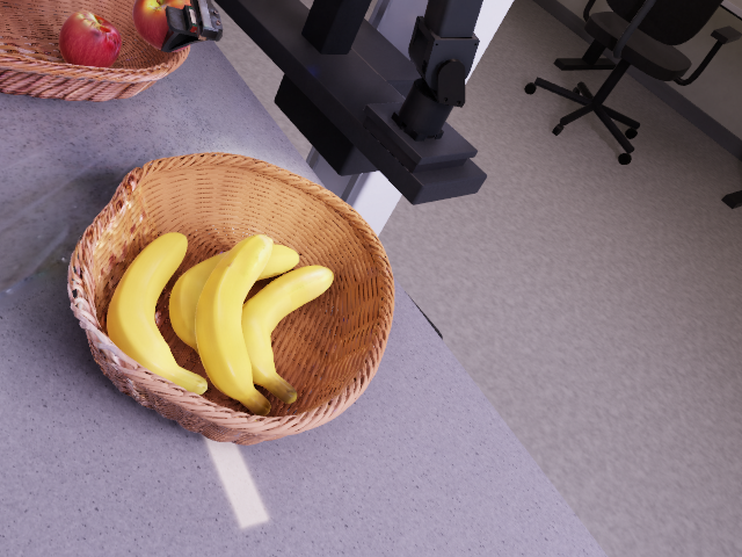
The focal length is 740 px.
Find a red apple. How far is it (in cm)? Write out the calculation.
Pixel: (85, 43)
Edge pixels: (59, 35), (121, 42)
Apparent size = √((121 - 59)² + (42 - 35)²) = 62 px
Real size ≈ 7.5 cm
Distance = focal length × real size / apparent size = 740 × 7.5 / 62 = 89.5 cm
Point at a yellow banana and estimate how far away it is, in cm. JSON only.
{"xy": [234, 283], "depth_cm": 67.8}
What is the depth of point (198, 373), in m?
0.68
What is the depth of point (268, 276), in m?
0.79
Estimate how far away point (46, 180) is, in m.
0.80
